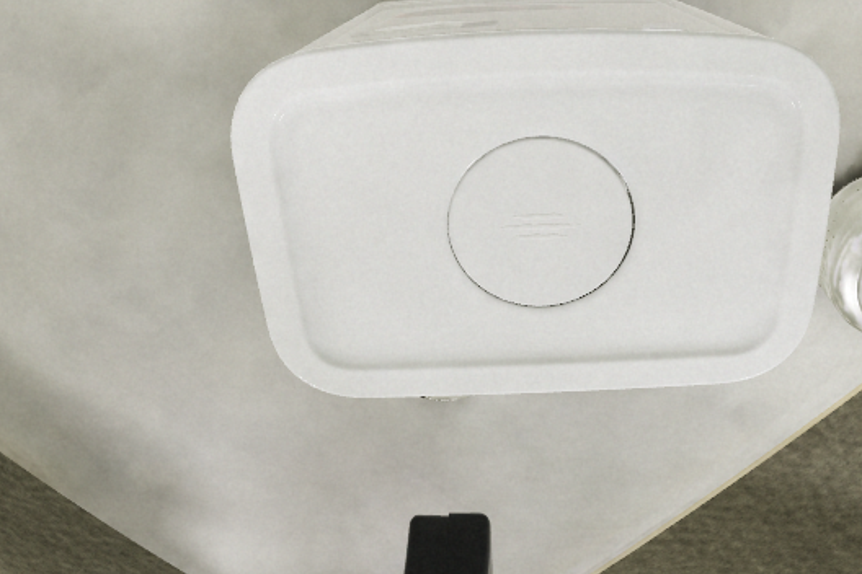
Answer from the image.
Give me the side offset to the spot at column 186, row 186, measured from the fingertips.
left 14.9 cm
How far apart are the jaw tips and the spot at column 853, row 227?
approx. 27.9 cm
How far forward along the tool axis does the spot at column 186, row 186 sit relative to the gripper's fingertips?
approx. 25.3 cm
